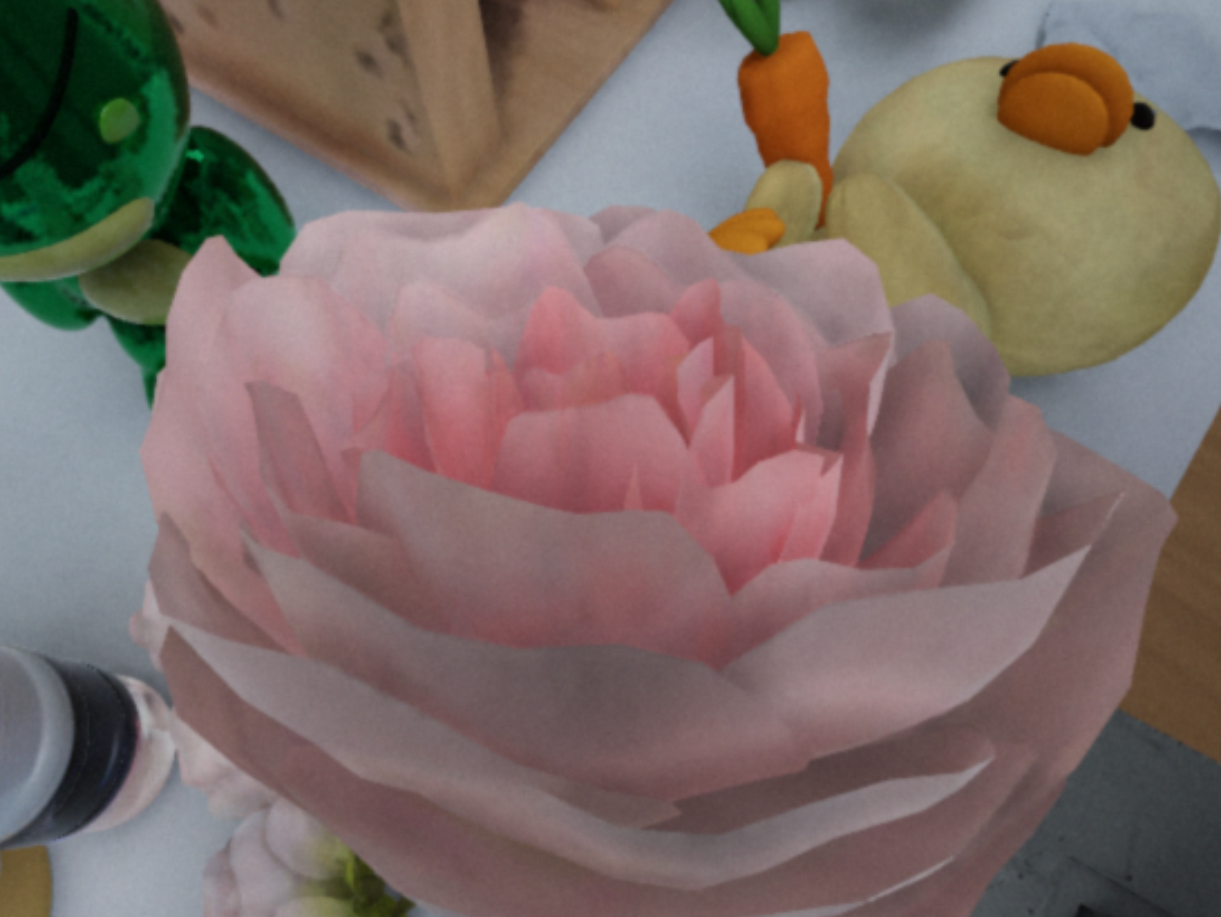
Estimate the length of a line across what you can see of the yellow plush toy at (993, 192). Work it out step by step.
Actual size ≈ 19.0 cm
Opposite edges: (742, 114), (1213, 261)
Size in the image = √((1213 - 742)² + (261 - 114)²) = 493 px
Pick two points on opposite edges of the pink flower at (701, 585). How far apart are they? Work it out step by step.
Actual size ≈ 7.4 cm
Opposite edges: (152, 554), (1144, 610)
Size in the image = √((1144 - 152)² + (610 - 554)²) = 994 px
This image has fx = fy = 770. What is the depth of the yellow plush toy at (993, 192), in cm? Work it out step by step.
Depth = focal length · actual size / size in the image = 770 · 19.0 / 493 = 29.7 cm
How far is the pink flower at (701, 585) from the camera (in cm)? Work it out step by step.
Depth = focal length · actual size / size in the image = 770 · 7.4 / 994 = 5.7 cm
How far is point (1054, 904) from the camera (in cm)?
72.5
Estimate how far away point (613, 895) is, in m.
0.064
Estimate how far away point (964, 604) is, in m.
0.043
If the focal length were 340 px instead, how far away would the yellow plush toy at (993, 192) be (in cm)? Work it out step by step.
Depth = focal length · actual size / size in the image = 340 · 19.0 / 493 = 13.1 cm
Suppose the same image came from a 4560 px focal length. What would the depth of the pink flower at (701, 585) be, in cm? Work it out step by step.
Depth = focal length · actual size / size in the image = 4560 · 7.4 / 994 = 33.9 cm
